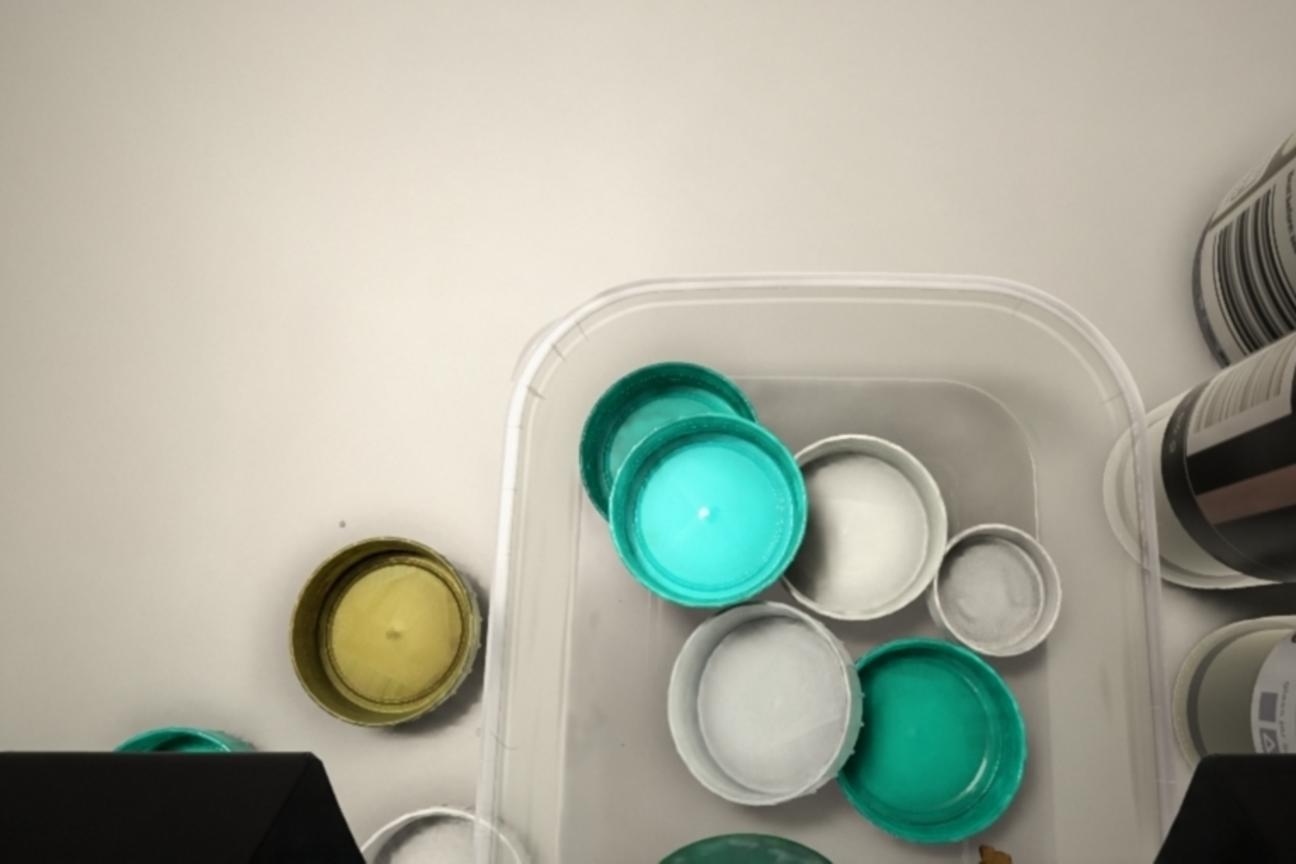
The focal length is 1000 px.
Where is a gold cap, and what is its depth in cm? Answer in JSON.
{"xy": [366, 624], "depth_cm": 22.8}
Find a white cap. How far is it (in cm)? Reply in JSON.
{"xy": [777, 732], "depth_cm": 20.9}
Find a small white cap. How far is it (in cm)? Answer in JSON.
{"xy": [1018, 588], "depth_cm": 22.2}
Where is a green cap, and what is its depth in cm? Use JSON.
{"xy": [713, 477], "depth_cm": 21.8}
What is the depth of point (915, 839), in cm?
20.1
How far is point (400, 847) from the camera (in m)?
0.217
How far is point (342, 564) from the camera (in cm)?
22.6
